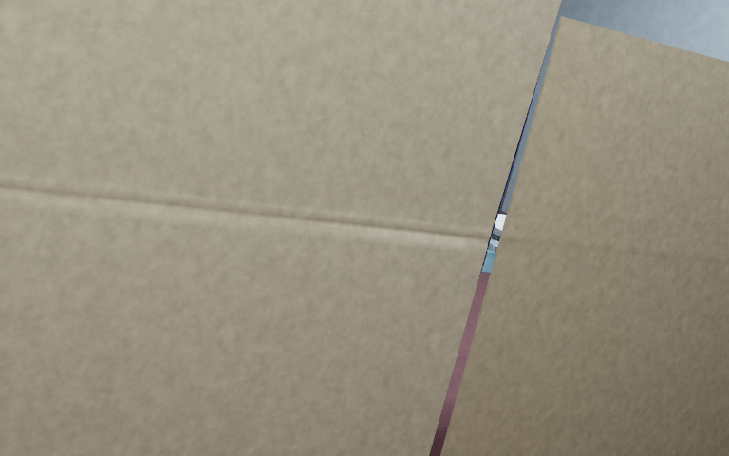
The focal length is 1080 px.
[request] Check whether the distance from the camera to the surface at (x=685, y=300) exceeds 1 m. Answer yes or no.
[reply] Yes
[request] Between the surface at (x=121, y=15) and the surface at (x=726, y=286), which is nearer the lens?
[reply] surface at (x=121, y=15)
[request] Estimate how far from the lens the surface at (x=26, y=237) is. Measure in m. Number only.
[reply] 1.88
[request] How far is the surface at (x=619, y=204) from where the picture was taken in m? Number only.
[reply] 2.65
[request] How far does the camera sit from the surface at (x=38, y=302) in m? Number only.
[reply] 1.93
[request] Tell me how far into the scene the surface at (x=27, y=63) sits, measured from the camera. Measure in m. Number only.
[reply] 1.78
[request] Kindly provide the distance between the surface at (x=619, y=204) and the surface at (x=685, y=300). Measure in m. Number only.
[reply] 0.43
